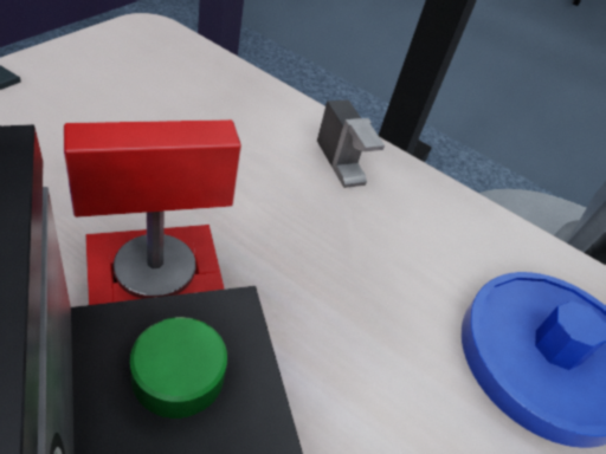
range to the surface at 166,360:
0.139 m
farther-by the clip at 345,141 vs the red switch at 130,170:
0.113 m
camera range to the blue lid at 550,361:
0.205 m
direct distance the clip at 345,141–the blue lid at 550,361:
0.125 m
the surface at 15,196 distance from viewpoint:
0.098 m
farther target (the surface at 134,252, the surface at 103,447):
the surface at 134,252
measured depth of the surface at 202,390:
0.136 m
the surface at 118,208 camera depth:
0.153 m
